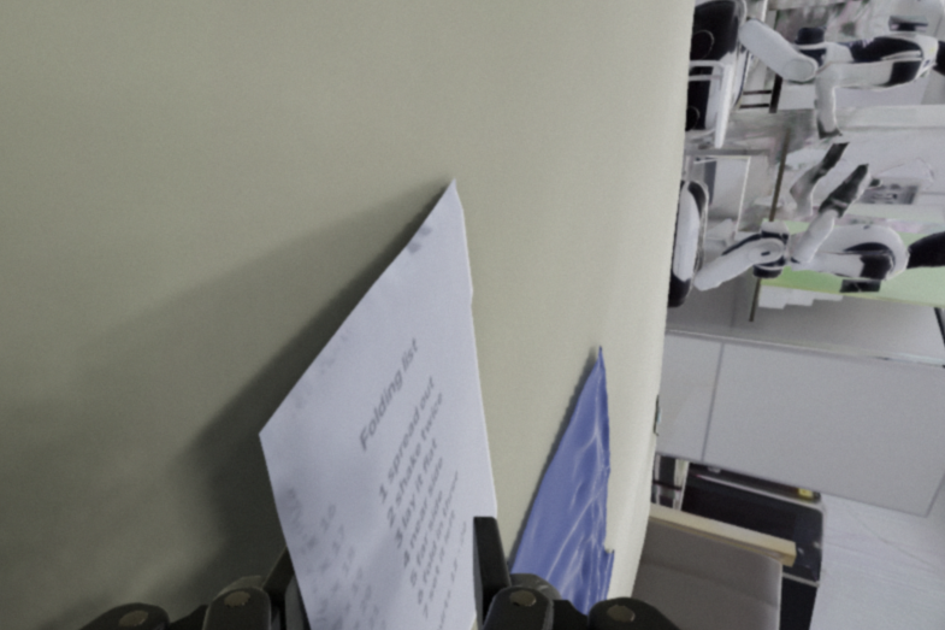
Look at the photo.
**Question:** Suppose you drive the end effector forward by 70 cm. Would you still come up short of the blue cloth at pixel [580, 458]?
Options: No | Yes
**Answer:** No

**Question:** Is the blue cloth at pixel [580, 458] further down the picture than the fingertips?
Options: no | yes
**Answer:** no

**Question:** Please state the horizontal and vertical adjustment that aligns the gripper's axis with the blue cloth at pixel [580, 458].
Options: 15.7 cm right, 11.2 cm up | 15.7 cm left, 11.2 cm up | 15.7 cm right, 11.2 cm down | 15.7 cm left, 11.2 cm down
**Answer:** 15.7 cm right, 11.2 cm down

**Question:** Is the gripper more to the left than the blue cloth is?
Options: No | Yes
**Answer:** Yes

